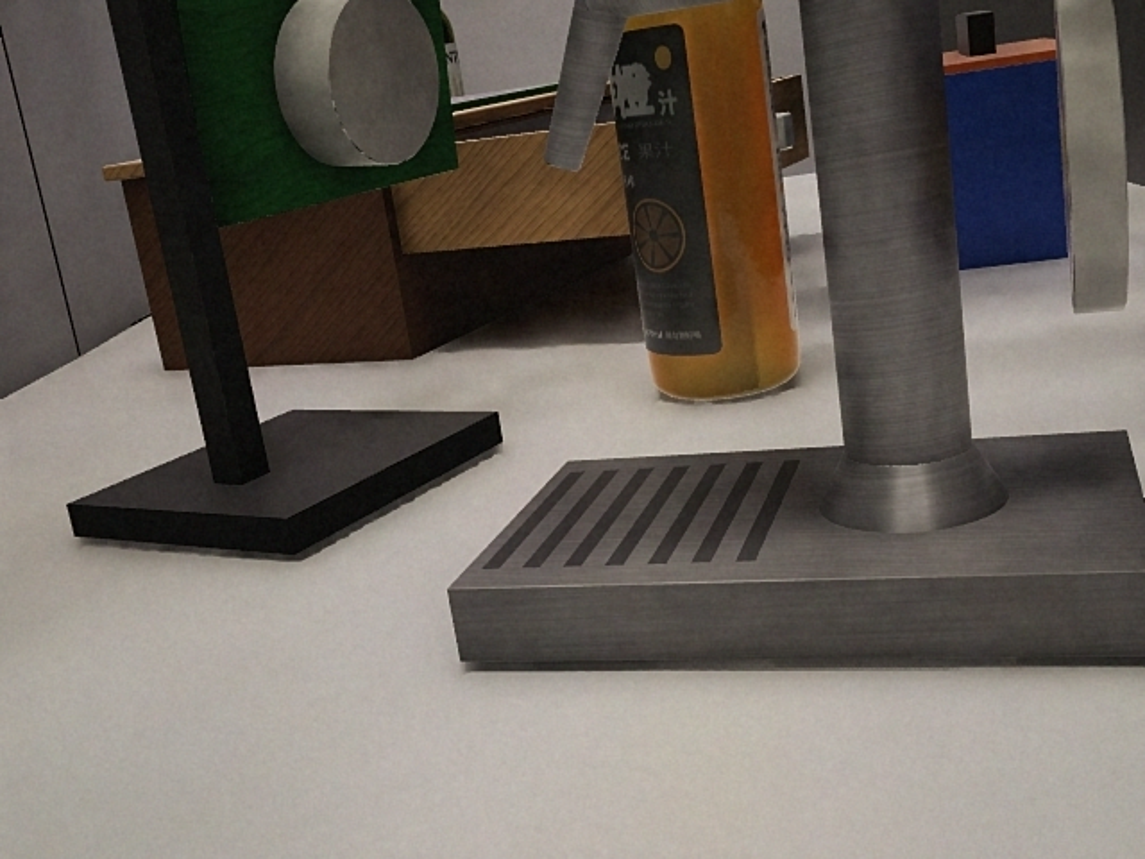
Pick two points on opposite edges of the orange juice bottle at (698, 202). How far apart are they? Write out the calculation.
Actual size: about 5.2 cm
Endpoints: (627, 211), (785, 193)
Size in pixels = sqrt((785 - 627)^2 + (211 - 193)^2) = 159 px
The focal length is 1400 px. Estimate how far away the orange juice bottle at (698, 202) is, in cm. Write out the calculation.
Distance = focal length * actual size / size in pixels = 1400 * 5.2 / 159 = 45.8 cm
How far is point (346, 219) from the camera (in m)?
0.607
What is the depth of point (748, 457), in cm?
34.0
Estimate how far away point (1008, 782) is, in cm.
21.8
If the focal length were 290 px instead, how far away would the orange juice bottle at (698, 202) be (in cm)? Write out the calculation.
Distance = focal length * actual size / size in pixels = 290 * 5.2 / 159 = 9.5 cm
